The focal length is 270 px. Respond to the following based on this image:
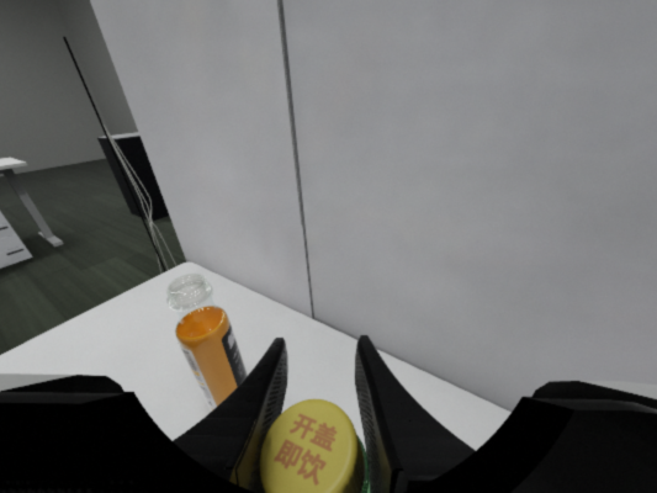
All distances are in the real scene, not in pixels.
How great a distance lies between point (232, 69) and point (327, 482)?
1.288 ft

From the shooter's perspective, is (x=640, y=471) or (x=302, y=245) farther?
(x=302, y=245)

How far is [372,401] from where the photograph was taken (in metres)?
0.085

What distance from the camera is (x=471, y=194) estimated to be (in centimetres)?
23.8

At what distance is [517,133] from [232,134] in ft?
1.100

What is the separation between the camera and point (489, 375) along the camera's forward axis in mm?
309

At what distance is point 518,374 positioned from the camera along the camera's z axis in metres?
0.287

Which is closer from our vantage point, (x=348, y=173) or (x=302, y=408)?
(x=302, y=408)

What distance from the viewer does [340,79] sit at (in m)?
0.258

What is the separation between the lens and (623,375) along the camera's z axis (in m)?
0.231

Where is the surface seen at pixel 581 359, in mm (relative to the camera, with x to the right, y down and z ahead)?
(235, 104, 245)

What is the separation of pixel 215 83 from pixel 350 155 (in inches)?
8.54

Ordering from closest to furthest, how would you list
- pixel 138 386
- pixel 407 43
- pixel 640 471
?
pixel 640 471, pixel 407 43, pixel 138 386

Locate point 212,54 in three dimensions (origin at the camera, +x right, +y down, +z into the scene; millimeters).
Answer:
(-143, -238, 330)

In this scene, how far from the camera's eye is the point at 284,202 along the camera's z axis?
37.5cm

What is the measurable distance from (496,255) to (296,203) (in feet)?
0.788

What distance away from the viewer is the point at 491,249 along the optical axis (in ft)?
0.815

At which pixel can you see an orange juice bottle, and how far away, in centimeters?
(196, 306), 25.1 centimeters
